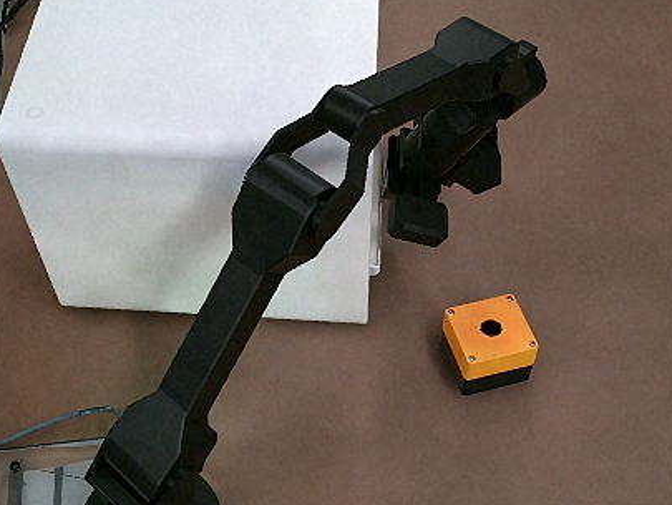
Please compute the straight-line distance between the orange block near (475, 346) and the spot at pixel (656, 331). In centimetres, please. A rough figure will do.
Approx. 23 cm

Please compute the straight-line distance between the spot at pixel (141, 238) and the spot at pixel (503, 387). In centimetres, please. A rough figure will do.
Approx. 41 cm

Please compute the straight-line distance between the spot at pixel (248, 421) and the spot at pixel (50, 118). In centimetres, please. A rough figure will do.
Approx. 37 cm

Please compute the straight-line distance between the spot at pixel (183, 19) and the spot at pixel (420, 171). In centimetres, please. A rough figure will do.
Approx. 29 cm

